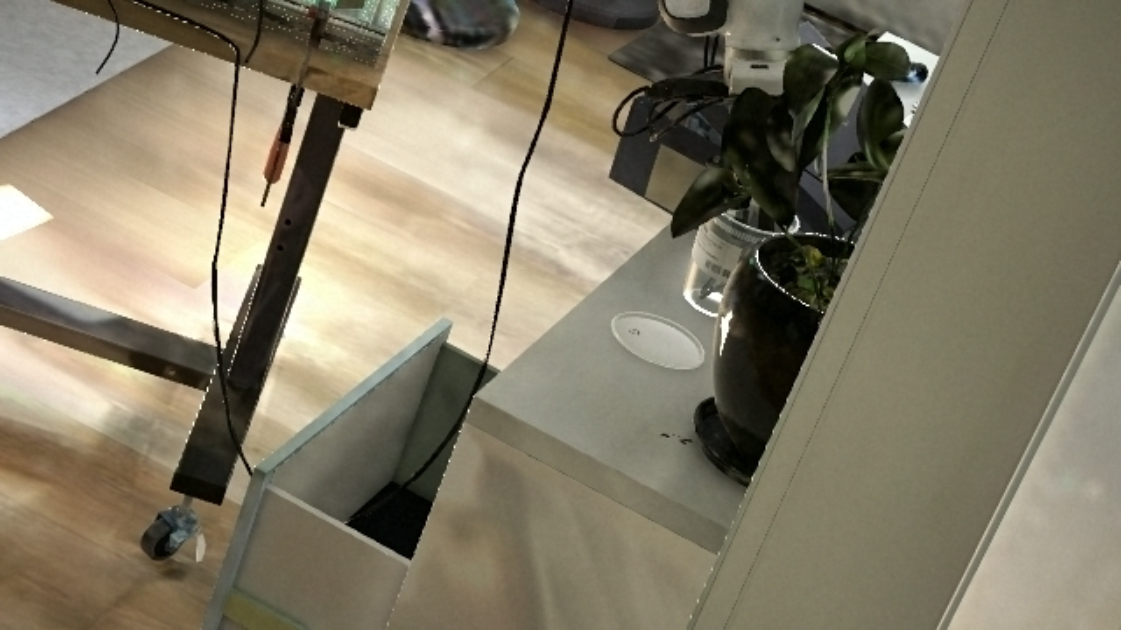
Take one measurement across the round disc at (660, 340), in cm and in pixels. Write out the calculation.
Real span ≈ 11.5 cm
Edges: (611, 324), (704, 355)
Span in the image = √((704 − 611)² + (355 − 324)²) = 98 px
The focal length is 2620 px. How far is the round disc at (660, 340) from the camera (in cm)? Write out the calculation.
Depth = focal length × real span / span in the image = 2620 × 11.5 / 98 = 307.4 cm
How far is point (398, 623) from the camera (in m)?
2.927
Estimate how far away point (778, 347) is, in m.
2.709
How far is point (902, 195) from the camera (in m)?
1.715
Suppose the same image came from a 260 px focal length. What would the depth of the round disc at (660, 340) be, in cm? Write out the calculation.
Depth = focal length × real span / span in the image = 260 × 11.5 / 98 = 30.5 cm
